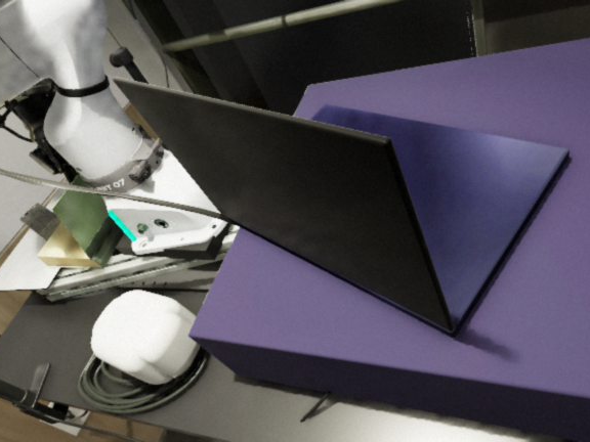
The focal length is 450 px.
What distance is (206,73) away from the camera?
6.390 feet

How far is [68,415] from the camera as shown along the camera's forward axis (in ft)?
4.450

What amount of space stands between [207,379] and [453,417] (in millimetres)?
328

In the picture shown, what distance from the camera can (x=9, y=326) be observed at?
0.892 m

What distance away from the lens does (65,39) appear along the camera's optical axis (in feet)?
1.851

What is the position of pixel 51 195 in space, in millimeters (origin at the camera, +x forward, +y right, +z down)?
(1339, -706, -73)

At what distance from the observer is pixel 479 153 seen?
499 mm

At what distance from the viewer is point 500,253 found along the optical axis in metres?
0.411

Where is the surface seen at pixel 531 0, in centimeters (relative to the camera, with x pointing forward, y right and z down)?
(126.7, 68.0, -63.6)

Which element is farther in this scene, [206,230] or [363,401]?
[206,230]

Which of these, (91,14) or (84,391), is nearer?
(91,14)

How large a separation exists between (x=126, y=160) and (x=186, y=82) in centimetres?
128.0

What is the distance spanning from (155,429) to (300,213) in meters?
1.589

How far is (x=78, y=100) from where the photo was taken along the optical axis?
60.4 centimetres

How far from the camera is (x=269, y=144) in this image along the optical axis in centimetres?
33.5

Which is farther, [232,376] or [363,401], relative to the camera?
[232,376]

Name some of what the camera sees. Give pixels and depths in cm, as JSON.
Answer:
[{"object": "white case", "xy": [152, 328], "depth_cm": 58.1}, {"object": "laptop", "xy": [412, 190], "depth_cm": 50.5}, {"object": "cable coil", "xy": [115, 401], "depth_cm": 64.6}]

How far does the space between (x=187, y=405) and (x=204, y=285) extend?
0.611 ft
